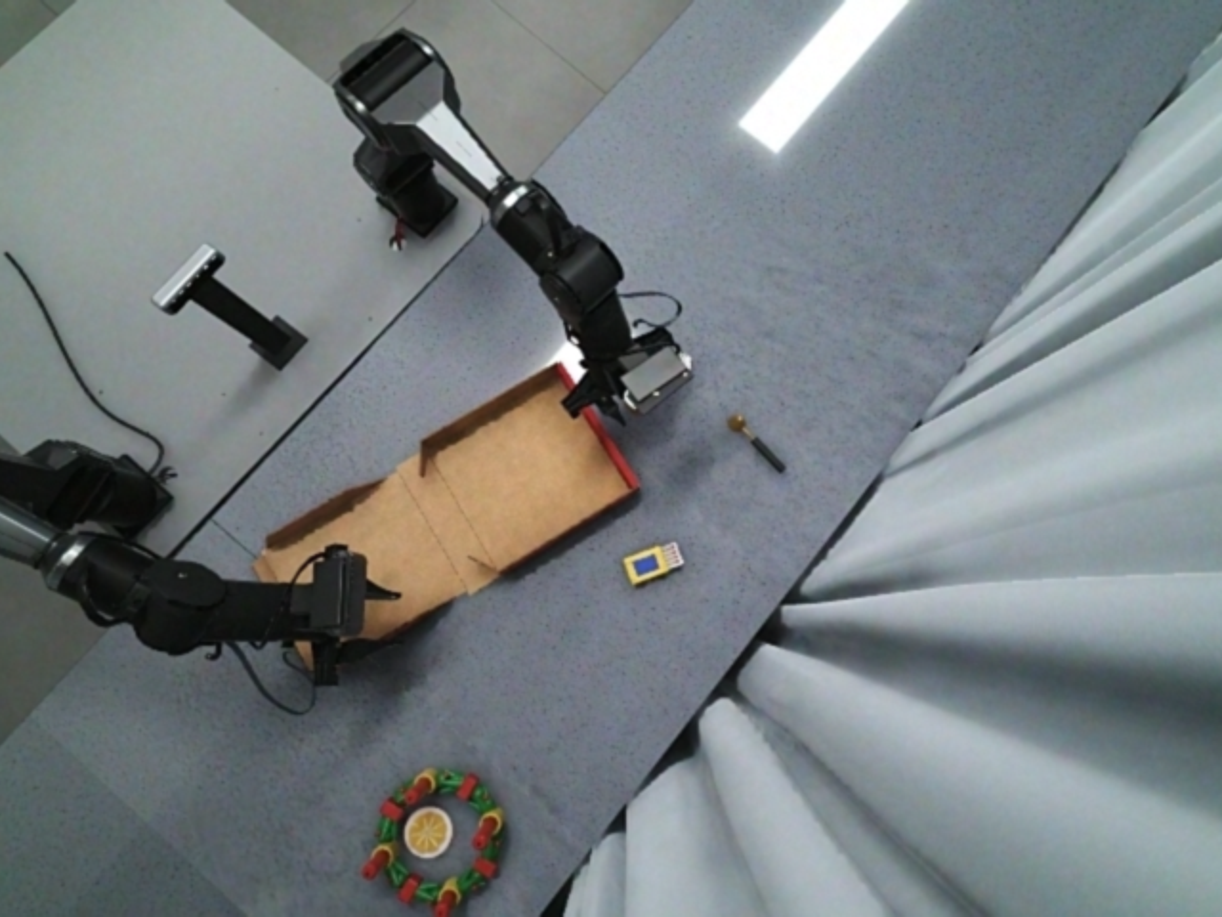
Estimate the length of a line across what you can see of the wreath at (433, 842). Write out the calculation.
Physical size ≈ 13.9 cm
Edge pixels: (385, 873), (494, 804)
Size in pixels = √((494 − 385)² + (873 − 804)²) = 129 px
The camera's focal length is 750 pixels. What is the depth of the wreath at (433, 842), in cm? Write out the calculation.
Depth = focal length × physical size / size in pixels = 750 × 13.9 / 129 = 80.8 cm
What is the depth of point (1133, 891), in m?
0.22
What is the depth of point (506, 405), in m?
0.96
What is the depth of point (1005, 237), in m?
1.03
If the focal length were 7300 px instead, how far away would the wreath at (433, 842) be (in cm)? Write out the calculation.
Depth = focal length × physical size / size in pixels = 7300 × 13.9 / 129 = 786.6 cm
